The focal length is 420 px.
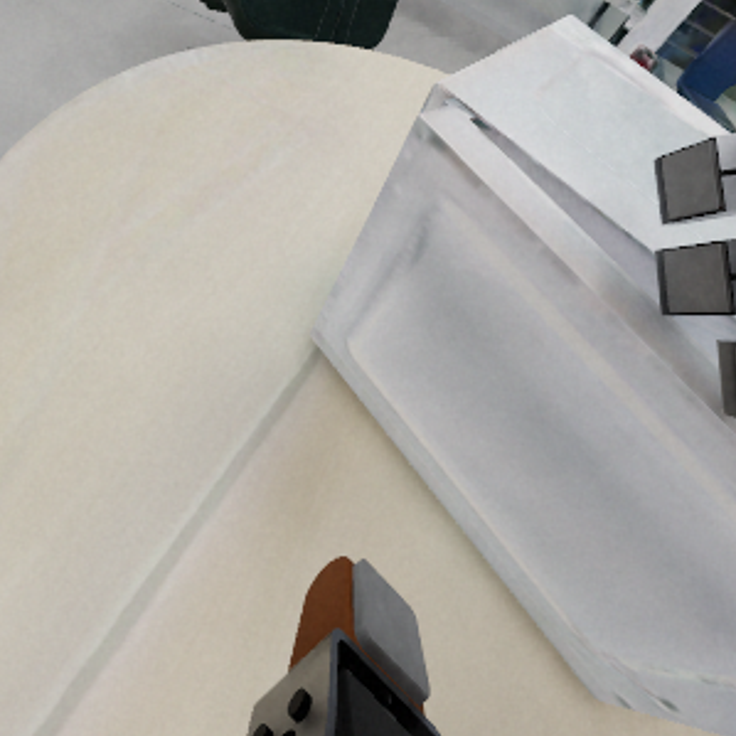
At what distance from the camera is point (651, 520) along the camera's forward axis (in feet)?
0.726

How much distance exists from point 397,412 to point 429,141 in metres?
0.216

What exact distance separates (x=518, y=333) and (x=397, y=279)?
0.273ft

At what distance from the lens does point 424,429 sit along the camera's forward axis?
1.093 ft

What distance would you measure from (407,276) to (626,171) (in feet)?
0.484

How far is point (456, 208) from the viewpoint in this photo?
7.68 inches

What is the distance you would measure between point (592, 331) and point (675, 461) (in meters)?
0.068

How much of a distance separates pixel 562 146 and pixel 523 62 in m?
0.086

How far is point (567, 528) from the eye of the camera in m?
0.273

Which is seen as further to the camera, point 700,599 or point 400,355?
point 400,355

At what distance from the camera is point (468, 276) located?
0.215m

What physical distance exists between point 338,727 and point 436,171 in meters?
0.192

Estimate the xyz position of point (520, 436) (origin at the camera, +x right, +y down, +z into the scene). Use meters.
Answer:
(0.094, 0.036, 0.258)

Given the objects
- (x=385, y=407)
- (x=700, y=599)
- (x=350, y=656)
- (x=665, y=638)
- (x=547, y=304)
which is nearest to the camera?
(x=350, y=656)

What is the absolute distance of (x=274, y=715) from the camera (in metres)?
0.093

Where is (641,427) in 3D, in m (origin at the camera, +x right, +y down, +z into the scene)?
(0.127, 0.024, 0.193)

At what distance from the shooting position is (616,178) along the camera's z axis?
21.3 centimetres

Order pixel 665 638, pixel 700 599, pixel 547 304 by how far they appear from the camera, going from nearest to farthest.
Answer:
pixel 547 304 → pixel 700 599 → pixel 665 638

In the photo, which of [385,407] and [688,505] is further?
[385,407]

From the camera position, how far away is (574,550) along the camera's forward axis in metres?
0.280

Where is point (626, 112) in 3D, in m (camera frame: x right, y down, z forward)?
(0.195, -0.189, 0.264)

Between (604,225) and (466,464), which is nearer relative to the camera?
(604,225)

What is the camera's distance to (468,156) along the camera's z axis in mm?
179
